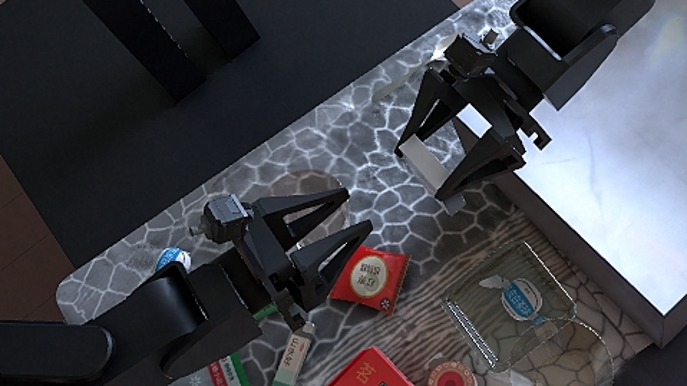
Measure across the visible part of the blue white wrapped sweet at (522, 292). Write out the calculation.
True span ~ 3.5 cm
Endpoints: (506, 309), (532, 283)
Span in pixels = sqrt((532 - 506)**2 + (309 - 283)**2) = 37 px
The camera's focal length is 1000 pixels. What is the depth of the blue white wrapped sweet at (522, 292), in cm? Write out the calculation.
Depth = focal length * true span / span in pixels = 1000 * 3.5 / 37 = 94.6 cm
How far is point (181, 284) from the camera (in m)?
0.813
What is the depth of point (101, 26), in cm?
144.4
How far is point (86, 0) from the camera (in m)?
1.135
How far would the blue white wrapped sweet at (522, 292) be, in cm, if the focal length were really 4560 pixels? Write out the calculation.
Depth = focal length * true span / span in pixels = 4560 * 3.5 / 37 = 431.4 cm
